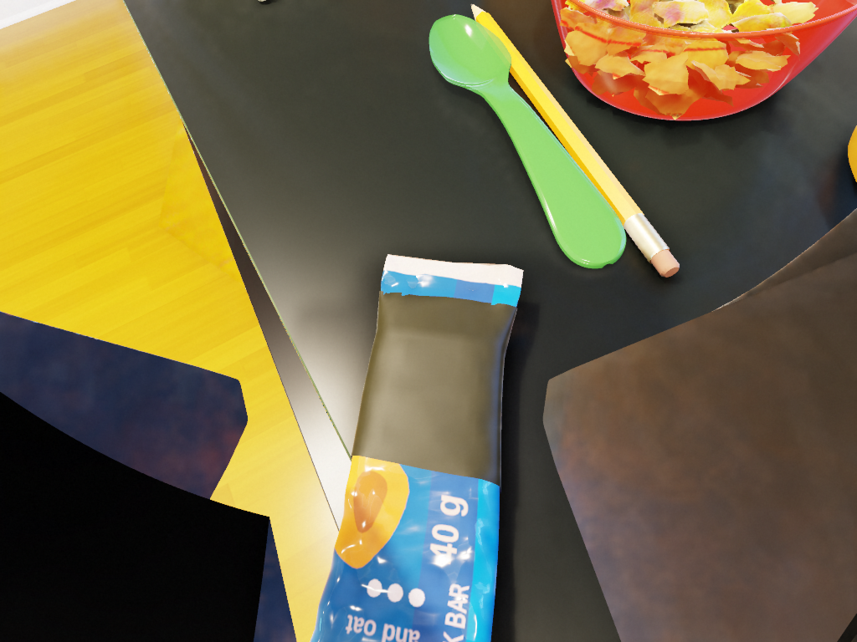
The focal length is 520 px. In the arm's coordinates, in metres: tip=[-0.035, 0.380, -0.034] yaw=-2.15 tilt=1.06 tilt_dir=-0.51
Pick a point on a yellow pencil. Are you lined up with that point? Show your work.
Yellow pencil: pixel (615, 198)
Going straight down, the gripper lands at: (413, 441)
Offset right in the picture ≈ 0.071 m
Offset up in the picture ≈ 0.088 m
Picture right, in the arm's axes = (cos(yaw), sin(yaw)) = (cos(-2.15), sin(-2.15)) = (-0.547, -0.837)
Picture up, in the arm's axes = (-sin(yaw), cos(yaw)) = (0.837, -0.547)
Move = offset right × picture right + offset up × picture up = 0.071 × (-0.547, -0.837) + 0.088 × (0.837, -0.547) = (0.035, -0.108) m
Target = tip + move = (-0.035, 0.380) + (0.035, -0.108) = (0.000, 0.272) m
Distance to move = √(0.035² + (-0.108)²) = 0.114 m
Lined up (within 0.02 m)? 0.114 ≥ 0.02, so no
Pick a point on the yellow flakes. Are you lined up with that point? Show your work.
Yellow flakes: pixel (695, 16)
Going straight down, the gripper lands at: (413, 441)
Offset right in the picture ≈ 0.111 m
Offset up in the picture ≈ 0.163 m
Picture right, in the arm's axes = (cos(yaw), sin(yaw)) = (cos(-2.15), sin(-2.15)) = (-0.547, -0.837)
Picture up, in the arm's axes = (-sin(yaw), cos(yaw)) = (0.837, -0.547)
Move = offset right × picture right + offset up × picture up = 0.111 × (-0.547, -0.837) + 0.163 × (0.837, -0.547) = (0.076, -0.182) m
Target = tip + move = (-0.035, 0.380) + (0.076, -0.182) = (0.041, 0.198) m
Distance to move = √(0.076² + (-0.182)²) = 0.197 m
Lined up (within 0.02 m)? 0.197 ≥ 0.02, so no
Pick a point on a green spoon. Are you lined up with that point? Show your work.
Green spoon: pixel (572, 224)
Going straight down, the gripper lands at: (413, 441)
Offset right in the picture ≈ 0.054 m
Offset up in the picture ≈ 0.078 m
Picture right, in the arm's axes = (cos(yaw), sin(yaw)) = (cos(-2.15), sin(-2.15)) = (-0.547, -0.837)
Picture up, in the arm's axes = (-sin(yaw), cos(yaw)) = (0.837, -0.547)
Move = offset right × picture right + offset up × picture up = 0.054 × (-0.547, -0.837) + 0.078 × (0.837, -0.547) = (0.036, -0.088) m
Target = tip + move = (-0.035, 0.380) + (0.036, -0.088) = (0.001, 0.292) m
Distance to move = √(0.036² + (-0.088)²) = 0.095 m
Lined up (within 0.02 m)? 0.095 ≥ 0.02, so no
